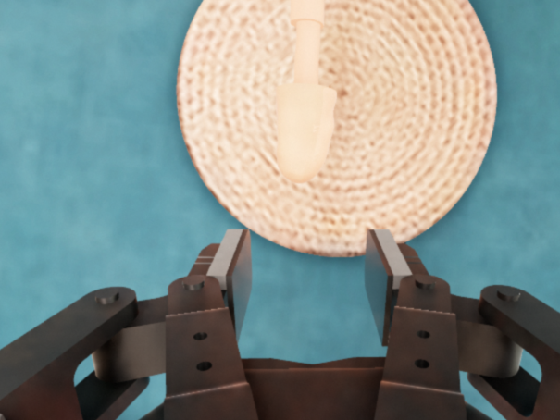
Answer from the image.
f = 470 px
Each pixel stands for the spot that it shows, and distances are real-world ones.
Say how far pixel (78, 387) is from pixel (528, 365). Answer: 23.0 cm.
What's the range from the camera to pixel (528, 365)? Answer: 24.1 cm.
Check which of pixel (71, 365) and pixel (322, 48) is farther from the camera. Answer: Pixel (322, 48).
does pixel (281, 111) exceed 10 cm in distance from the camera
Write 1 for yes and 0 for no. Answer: 1
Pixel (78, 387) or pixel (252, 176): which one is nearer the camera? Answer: Pixel (78, 387).
